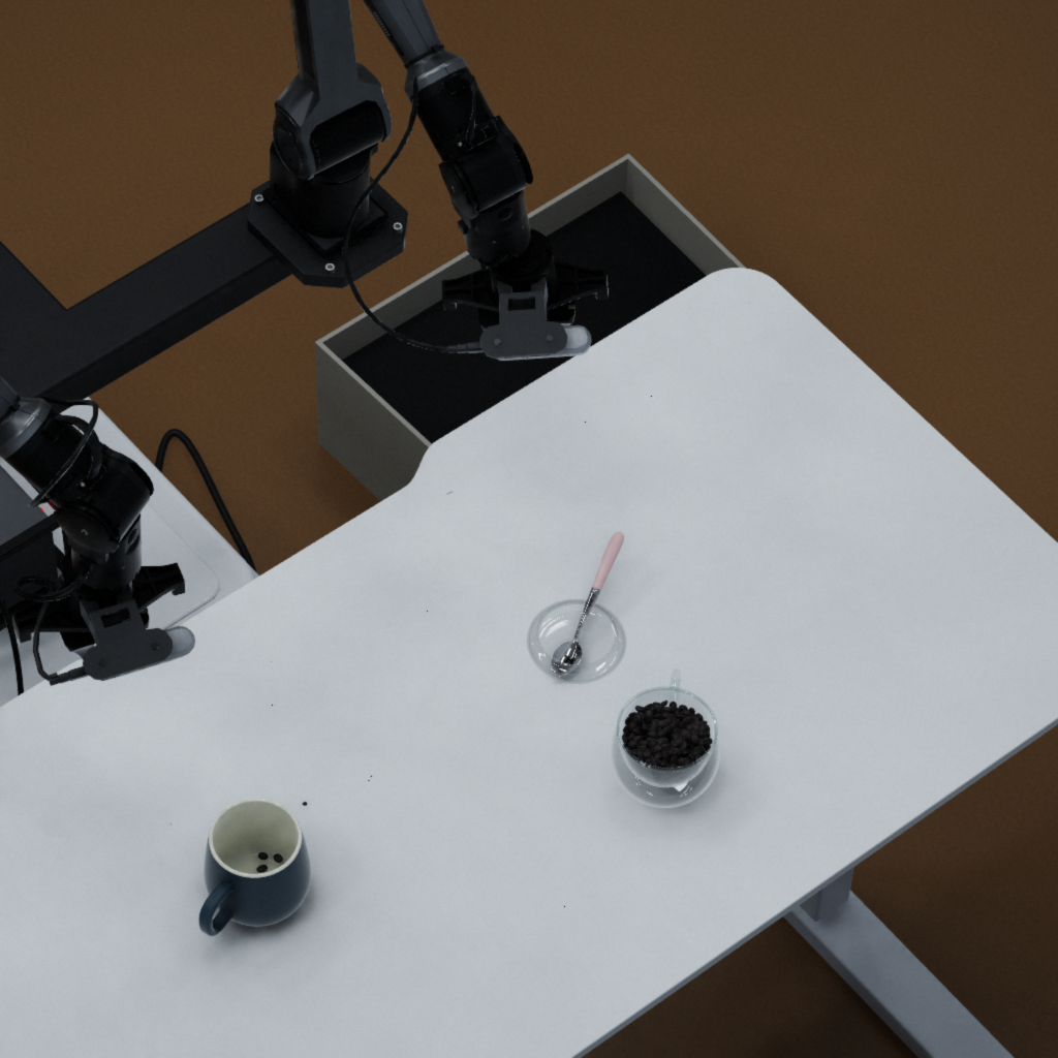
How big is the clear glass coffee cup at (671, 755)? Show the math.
Actual size: about 10.6 cm
Edges: (632, 696), (698, 796)
Size in pixels = sqrt((698 - 632)^2 + (796 - 696)^2) = 120 px
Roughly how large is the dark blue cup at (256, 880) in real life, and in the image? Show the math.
Actual size: about 11.1 cm
Edges: (252, 925), (264, 798)
Size in pixels = sqrt((264 - 252)^2 + (925 - 798)^2) = 128 px
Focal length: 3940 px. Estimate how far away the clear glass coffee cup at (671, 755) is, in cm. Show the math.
Distance from the camera = focal length * actual size / size in pixels = 3940 * 10.6 / 120 = 348.0 cm
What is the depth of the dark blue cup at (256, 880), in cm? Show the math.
Distance from the camera = focal length * actual size / size in pixels = 3940 * 11.1 / 128 = 341.7 cm
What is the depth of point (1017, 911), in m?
4.338
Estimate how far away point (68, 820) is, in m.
3.500
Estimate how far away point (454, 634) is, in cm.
362.9
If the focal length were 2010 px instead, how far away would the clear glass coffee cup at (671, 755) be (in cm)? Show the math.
Distance from the camera = focal length * actual size / size in pixels = 2010 * 10.6 / 120 = 177.6 cm
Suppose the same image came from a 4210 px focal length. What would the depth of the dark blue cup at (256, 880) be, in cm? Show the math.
Distance from the camera = focal length * actual size / size in pixels = 4210 * 11.1 / 128 = 365.1 cm
